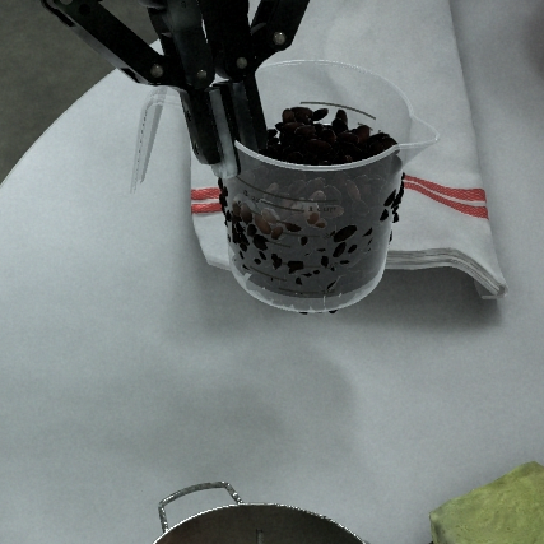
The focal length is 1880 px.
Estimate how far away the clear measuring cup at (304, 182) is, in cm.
81.7
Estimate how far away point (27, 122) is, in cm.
237.7
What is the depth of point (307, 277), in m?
0.794
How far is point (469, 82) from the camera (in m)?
1.051
